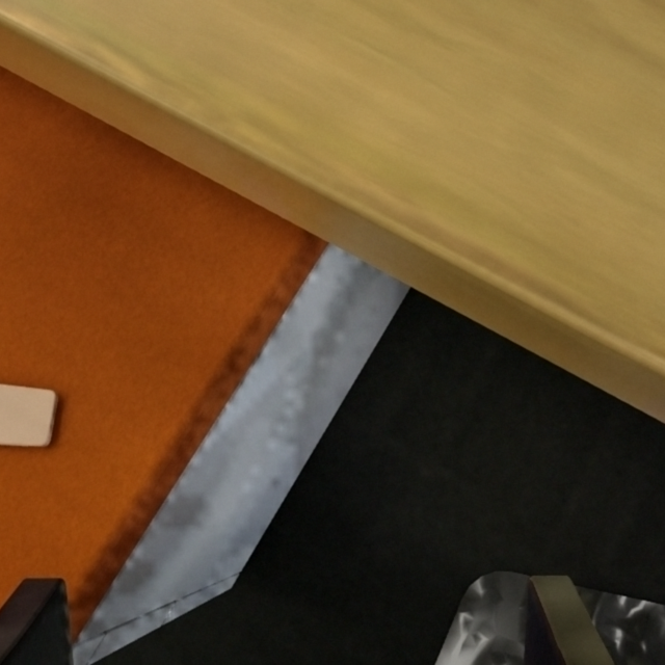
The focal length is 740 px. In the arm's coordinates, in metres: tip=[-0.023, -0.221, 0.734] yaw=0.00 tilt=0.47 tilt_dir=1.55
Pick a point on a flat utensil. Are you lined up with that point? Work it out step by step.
Flat utensil: at (0, 420)
Spot straight below the gripper: (339, 536)
Offset right in the image ~ -0.126 m
Offset up in the image ~ 0.052 m
Image right, in the arm's axes = (cos(yaw), sin(yaw)) = (cos(0.00), sin(0.00)) = (1.000, 0.000)
Image up, in the arm's axes = (-sin(yaw), cos(yaw)) = (0.000, 1.000)
Move = offset right * image right + offset up * image up = -0.126 * (1.000, 0.000) + 0.052 * (0.000, 1.000) = (-0.126, 0.052) m
Goal = tip + move = (-0.023, -0.221) + (-0.126, 0.052) = (-0.149, -0.169) m
Distance to move = sqrt((-0.126)**2 + 0.052**2) = 0.136 m
Lined up (within 0.02 m)? 0.136 >= 0.02, so no
